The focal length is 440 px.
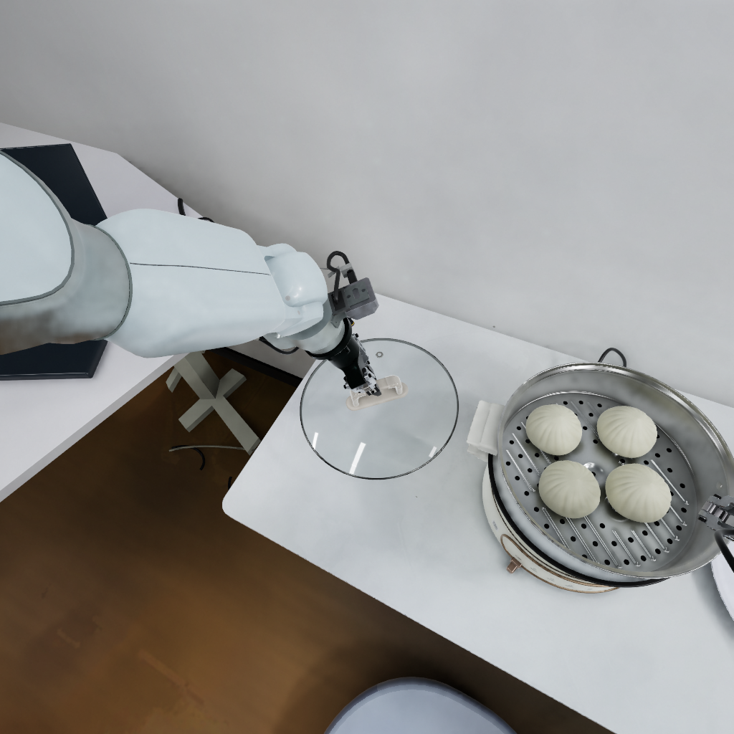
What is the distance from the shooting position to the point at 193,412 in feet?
5.719

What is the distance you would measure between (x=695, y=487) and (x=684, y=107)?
19.53 inches

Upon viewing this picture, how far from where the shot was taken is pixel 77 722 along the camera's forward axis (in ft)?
4.079

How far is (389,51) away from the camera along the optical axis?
62.5 cm

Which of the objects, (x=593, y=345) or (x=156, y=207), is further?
(x=156, y=207)

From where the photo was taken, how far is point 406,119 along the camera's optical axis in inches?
27.27

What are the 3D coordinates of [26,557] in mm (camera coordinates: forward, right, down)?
(1510, -1180, 659)

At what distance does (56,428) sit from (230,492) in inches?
11.75

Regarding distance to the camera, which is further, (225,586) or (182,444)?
(182,444)

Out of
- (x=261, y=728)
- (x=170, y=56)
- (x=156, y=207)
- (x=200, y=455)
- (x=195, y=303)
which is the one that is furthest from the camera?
(x=200, y=455)

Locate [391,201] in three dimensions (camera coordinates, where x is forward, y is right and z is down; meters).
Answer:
(0.835, 0.046, -0.317)

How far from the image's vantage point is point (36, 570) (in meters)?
1.484

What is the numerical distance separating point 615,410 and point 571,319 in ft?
0.870

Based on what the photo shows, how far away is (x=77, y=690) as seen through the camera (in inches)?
50.59

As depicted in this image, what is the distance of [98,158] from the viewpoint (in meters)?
1.118

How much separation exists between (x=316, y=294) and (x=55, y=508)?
65.77 inches

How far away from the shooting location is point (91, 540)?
5.004 ft
